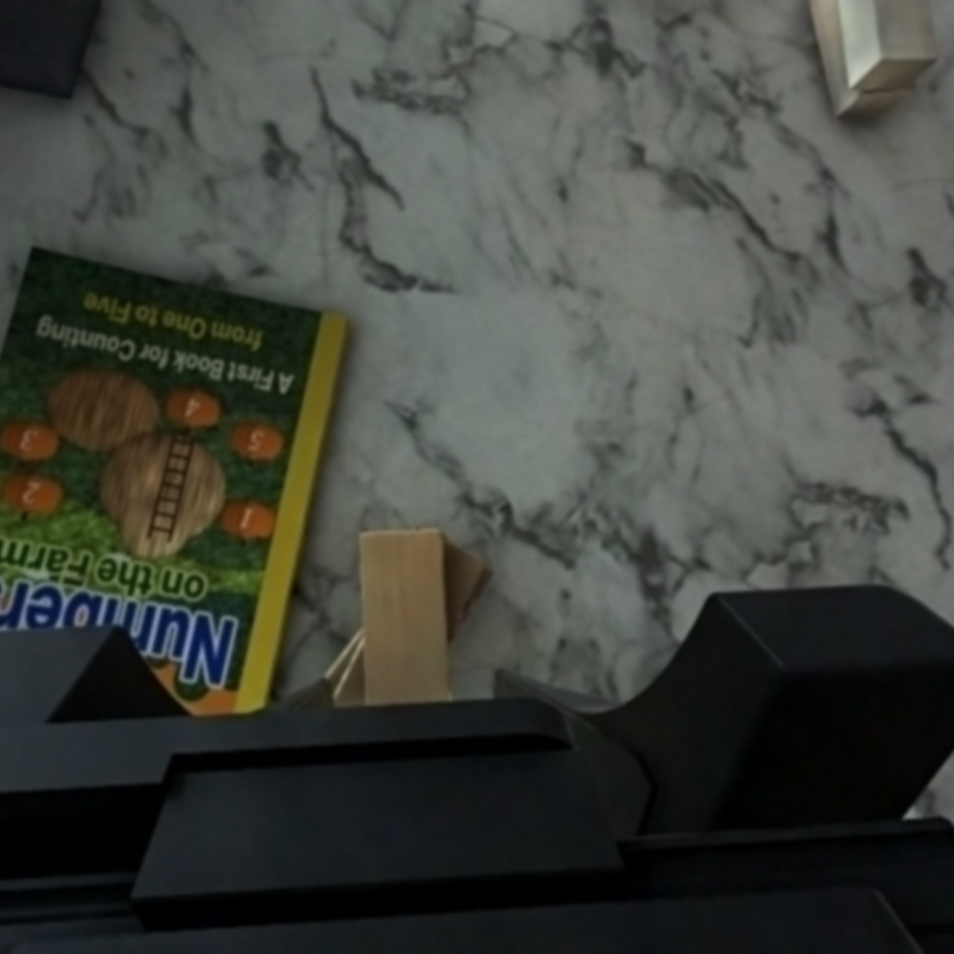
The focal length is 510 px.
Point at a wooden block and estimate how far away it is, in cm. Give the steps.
Location: (394, 656)
Edges: (363, 619), (445, 615)
Span in the image = sqrt((445 - 363)^2 + (619 - 615)^2) = 82 px
True span ≈ 2.4 cm
Distance = focal length * true span / span in the image = 510 * 2.4 / 82 = 14.9 cm
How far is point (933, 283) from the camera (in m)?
0.234
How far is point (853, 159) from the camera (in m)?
0.239
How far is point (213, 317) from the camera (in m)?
0.214
